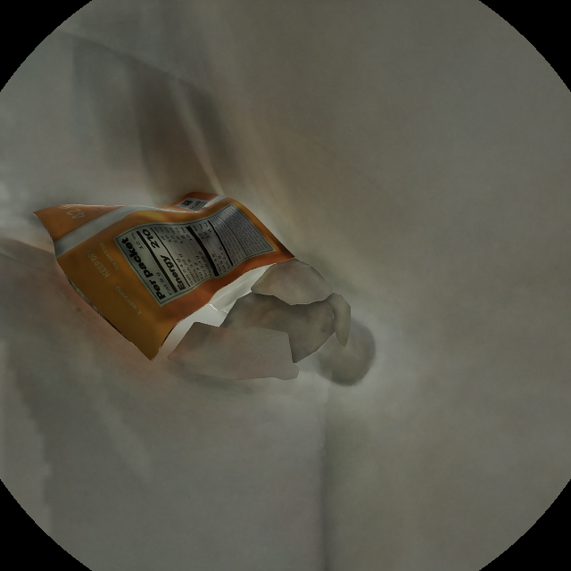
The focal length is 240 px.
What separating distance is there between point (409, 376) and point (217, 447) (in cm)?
16.5

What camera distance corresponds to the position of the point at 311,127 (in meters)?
0.108

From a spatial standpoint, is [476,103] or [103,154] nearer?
[476,103]

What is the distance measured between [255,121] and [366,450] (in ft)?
0.760

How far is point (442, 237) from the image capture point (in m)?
0.120

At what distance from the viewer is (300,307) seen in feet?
0.838

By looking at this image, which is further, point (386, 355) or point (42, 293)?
point (386, 355)

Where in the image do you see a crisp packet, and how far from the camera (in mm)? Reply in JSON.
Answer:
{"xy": [113, 273], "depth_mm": 102}

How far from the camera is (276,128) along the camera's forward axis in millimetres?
122

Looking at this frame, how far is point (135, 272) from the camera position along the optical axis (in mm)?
113

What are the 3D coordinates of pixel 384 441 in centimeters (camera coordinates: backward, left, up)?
(-13.0, -6.9, -10.8)

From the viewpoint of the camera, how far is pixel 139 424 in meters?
0.081

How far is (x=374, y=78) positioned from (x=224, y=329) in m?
0.187

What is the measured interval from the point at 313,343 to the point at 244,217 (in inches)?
5.41

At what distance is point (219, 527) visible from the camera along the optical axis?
0.183 feet

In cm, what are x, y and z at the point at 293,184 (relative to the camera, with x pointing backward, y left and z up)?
(-15.9, -0.5, 7.2)

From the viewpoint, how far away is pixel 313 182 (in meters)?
0.145

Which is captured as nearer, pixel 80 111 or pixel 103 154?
pixel 80 111
